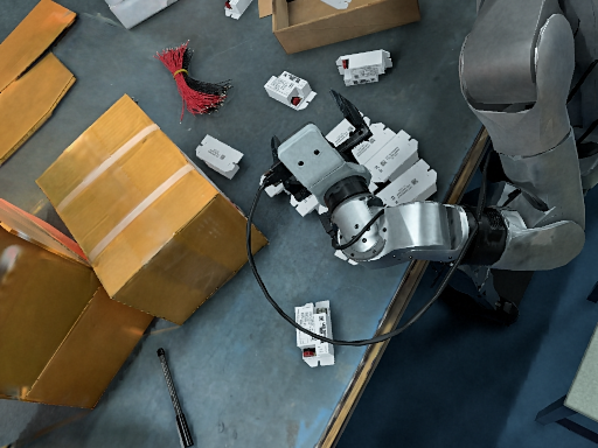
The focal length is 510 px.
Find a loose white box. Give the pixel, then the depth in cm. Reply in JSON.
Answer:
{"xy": [220, 158], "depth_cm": 79.5}

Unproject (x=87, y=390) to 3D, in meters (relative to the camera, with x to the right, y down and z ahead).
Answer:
(-0.289, 0.227, 0.694)

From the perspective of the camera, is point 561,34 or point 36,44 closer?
point 561,34

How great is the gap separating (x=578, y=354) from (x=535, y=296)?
0.544ft

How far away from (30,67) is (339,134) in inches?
29.04

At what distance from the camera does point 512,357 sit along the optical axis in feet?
4.208

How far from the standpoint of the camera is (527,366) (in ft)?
4.147

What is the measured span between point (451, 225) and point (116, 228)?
1.294ft

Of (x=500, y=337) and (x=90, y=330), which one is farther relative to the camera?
(x=500, y=337)

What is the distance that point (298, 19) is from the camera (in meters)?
0.892

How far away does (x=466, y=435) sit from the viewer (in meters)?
1.246

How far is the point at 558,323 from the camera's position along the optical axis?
128.0cm

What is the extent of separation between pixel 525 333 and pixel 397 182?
82.5cm

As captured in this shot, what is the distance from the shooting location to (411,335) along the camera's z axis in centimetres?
137.9

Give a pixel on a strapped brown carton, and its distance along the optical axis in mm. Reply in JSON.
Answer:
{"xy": [154, 190], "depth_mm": 630}

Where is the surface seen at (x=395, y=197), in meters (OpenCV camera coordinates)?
(0.128, -0.035, 0.676)

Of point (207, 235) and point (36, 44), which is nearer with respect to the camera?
point (207, 235)

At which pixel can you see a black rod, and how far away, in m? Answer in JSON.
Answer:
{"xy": [183, 440], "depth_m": 0.650}

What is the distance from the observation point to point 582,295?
128.8 cm

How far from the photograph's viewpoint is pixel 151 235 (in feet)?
1.980
